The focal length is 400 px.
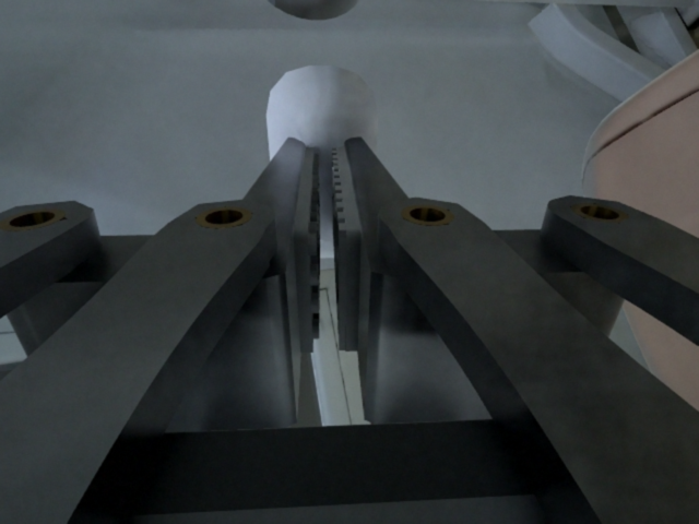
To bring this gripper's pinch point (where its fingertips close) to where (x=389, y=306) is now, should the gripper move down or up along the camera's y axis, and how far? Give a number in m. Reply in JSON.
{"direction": "down", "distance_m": 0.025}

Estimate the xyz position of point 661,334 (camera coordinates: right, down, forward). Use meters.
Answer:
(0.328, 0.076, 0.424)

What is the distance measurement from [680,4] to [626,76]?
0.819 ft

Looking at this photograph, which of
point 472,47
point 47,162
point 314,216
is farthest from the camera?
point 472,47

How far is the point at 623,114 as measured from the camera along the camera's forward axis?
46.6cm

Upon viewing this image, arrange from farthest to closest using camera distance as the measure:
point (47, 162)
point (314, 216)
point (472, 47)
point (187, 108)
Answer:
point (472, 47) > point (187, 108) > point (47, 162) > point (314, 216)

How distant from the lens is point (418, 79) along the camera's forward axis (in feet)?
3.14

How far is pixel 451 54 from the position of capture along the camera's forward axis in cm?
100.6

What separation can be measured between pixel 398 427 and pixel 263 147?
84.7cm

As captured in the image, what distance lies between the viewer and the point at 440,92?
0.96 meters

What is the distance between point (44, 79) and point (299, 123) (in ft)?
3.13

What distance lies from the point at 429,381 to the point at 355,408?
44.3cm

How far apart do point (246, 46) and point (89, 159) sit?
0.41 metres

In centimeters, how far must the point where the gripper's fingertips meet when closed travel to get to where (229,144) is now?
77.0

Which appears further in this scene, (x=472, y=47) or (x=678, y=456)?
(x=472, y=47)

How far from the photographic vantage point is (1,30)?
31.42 inches

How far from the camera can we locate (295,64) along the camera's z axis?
904 mm

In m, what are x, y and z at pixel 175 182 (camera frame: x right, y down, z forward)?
(-0.328, -0.149, 0.758)

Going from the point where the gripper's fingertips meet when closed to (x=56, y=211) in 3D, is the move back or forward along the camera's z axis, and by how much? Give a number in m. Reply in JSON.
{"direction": "back", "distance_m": 0.059}

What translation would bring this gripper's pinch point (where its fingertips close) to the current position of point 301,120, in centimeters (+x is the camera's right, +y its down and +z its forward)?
(-0.5, -1.3, -1.1)

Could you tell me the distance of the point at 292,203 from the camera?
6.1 centimetres

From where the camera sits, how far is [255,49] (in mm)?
897

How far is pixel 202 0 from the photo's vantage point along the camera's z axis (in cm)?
91.7

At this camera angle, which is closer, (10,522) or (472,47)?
(10,522)

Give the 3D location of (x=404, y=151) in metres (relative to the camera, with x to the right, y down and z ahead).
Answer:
(0.120, -0.242, 0.880)

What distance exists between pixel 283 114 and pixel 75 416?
0.09 metres
